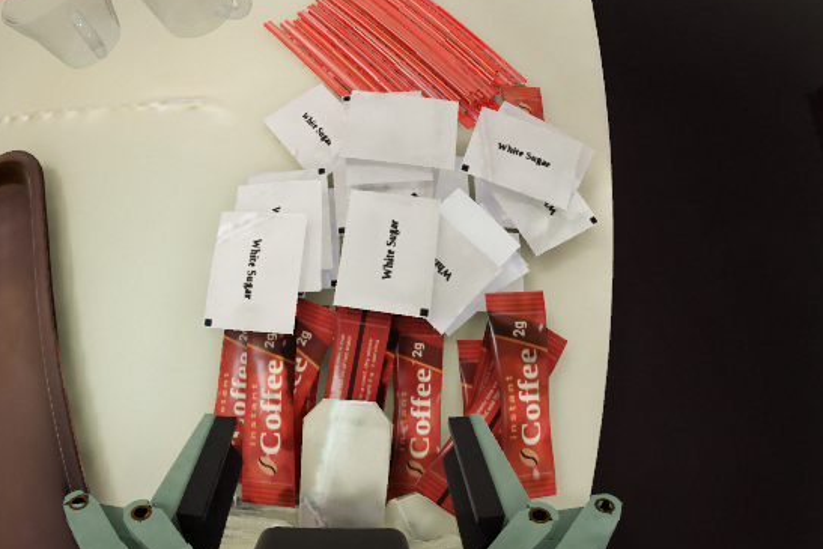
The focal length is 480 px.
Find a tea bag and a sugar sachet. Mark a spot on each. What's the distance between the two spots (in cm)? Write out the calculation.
Tea bag: at (351, 465), depth ≈ 20.0 cm
Sugar sachet: at (252, 289), depth ≈ 21.6 cm
Difference across the image ≈ 8.9 cm
Depth difference = 21.6 − 20.0 = 1.6 cm
Straight-line distance = √(difference across the image² + depth difference²) = √(8.9² + 1.6²) = 9.0 cm
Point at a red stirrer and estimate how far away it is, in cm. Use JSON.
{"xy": [399, 78], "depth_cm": 27.2}
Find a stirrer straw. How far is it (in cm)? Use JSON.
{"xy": [405, 20], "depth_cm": 28.6}
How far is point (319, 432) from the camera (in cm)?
20.5
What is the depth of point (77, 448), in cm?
21.9
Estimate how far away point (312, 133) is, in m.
0.27
